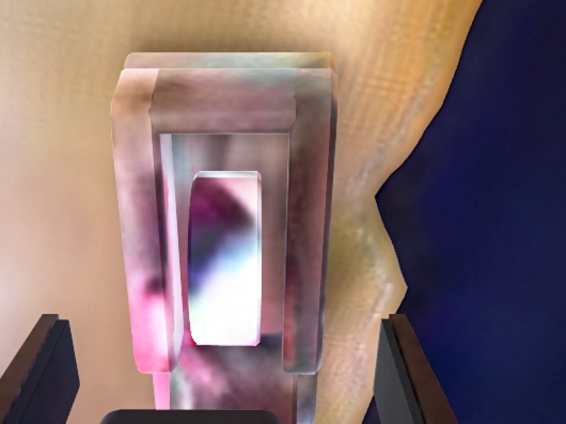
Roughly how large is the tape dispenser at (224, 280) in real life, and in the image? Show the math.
Real size: about 4.5 cm
Opposite edges: (224, 171), (224, 344)
Size in the image = 344 - 171 = 173 px
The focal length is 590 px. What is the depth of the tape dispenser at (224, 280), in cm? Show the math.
Distance from the camera = focal length * real size / size in the image = 590 * 4.5 / 173 = 15.3 cm
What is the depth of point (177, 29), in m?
0.185
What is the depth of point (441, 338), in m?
0.233
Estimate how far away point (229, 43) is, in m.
0.187
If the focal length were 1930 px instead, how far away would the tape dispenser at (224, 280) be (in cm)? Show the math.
Distance from the camera = focal length * real size / size in the image = 1930 * 4.5 / 173 = 50.2 cm
